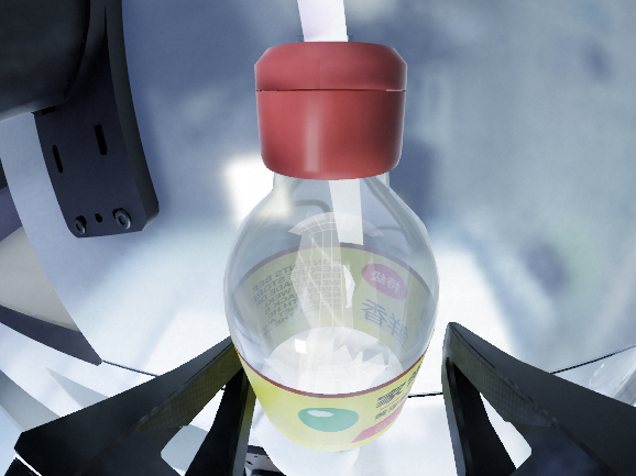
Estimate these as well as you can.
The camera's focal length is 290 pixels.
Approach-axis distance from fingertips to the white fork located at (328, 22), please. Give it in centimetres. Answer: approx. 2.2 cm
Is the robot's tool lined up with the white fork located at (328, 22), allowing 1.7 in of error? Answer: no
